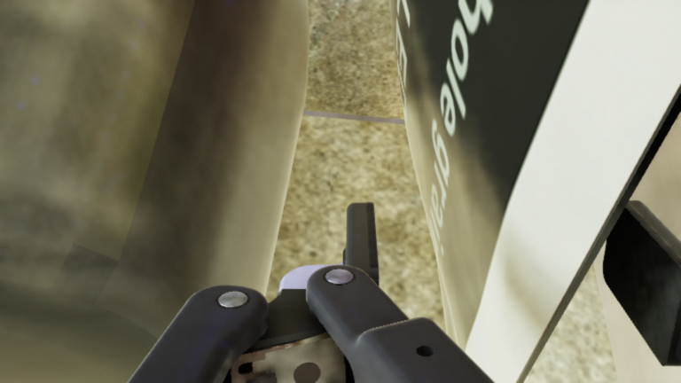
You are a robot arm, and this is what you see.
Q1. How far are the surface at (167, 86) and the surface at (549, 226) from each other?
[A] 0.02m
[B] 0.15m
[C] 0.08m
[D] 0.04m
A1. B

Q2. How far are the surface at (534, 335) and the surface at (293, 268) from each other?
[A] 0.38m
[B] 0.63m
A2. A

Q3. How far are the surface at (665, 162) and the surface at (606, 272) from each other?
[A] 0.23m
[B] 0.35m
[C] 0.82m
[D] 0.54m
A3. B

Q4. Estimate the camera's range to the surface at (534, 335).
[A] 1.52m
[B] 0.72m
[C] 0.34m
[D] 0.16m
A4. D

